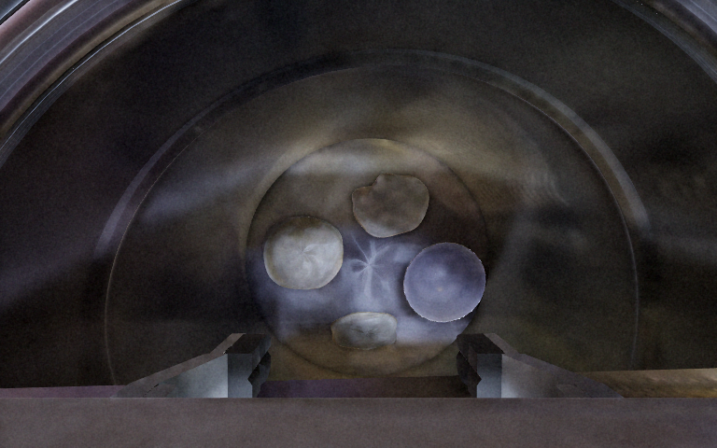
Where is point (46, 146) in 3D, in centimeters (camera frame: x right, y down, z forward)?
(-14.5, -3.6, 11.1)

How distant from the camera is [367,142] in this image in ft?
1.413

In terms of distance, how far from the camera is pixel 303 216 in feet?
1.464

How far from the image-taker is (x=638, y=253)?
0.206 meters

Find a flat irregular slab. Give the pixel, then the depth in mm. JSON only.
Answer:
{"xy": [382, 213], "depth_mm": 430}

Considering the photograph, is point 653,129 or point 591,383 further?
point 653,129

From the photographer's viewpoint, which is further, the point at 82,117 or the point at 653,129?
the point at 653,129

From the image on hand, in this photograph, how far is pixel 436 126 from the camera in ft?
1.010

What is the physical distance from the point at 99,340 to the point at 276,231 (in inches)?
10.43

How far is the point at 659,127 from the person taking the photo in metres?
0.147

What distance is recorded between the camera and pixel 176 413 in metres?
0.045

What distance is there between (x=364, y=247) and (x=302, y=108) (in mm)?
277

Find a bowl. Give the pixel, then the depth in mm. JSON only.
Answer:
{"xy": [457, 281], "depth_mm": 454}

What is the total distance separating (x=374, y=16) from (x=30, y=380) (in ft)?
1.000

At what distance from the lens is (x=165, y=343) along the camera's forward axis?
0.260m

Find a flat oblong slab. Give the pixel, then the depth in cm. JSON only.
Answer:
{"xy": [367, 326], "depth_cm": 45.8}

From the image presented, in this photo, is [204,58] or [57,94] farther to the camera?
[204,58]

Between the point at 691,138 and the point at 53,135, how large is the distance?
1.103 feet

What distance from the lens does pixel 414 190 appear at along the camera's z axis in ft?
1.404

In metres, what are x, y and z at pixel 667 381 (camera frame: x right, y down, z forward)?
(0.129, 0.066, 0.100)
